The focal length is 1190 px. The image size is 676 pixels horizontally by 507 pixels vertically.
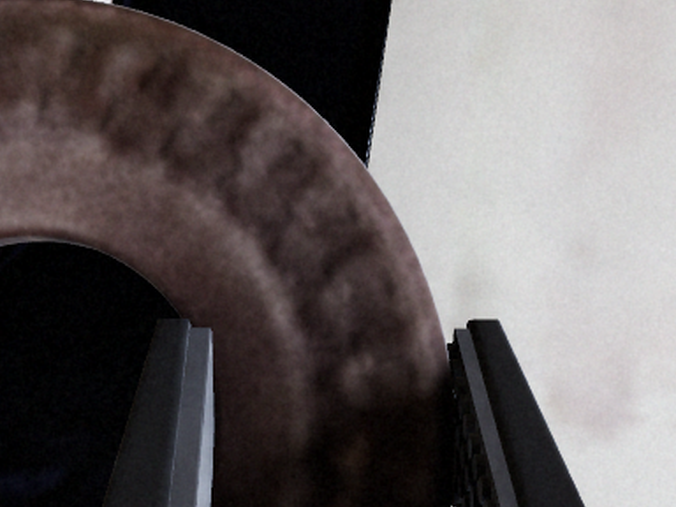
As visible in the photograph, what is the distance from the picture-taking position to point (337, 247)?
0.162 m

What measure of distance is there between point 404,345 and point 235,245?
0.028 m

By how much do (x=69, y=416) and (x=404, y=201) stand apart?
0.081 meters

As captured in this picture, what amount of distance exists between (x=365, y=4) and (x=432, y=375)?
0.109 metres

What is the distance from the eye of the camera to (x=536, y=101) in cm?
25.2

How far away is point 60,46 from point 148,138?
0.058ft

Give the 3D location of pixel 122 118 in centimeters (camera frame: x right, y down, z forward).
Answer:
(-3.0, -1.9, 16.6)

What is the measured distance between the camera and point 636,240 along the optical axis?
251mm

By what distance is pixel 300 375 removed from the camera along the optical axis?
16.6cm

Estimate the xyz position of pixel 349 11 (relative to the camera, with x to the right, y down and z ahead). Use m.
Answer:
(0.002, -0.050, 0.243)

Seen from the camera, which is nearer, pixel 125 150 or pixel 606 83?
pixel 125 150

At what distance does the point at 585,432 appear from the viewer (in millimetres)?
247

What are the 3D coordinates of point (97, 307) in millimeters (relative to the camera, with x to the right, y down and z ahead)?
(-48, 11, 233)

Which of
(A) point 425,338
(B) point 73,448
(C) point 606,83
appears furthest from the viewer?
(C) point 606,83

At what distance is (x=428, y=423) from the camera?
6.20 inches

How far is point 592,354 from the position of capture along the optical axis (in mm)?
249

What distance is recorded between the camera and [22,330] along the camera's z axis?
232 mm

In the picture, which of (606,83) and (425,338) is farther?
(606,83)

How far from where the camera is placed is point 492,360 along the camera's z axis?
0.156 m

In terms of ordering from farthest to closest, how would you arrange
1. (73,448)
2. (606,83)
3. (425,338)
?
(606,83)
(73,448)
(425,338)

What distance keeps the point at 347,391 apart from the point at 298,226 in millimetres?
24

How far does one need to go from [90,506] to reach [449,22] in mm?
123
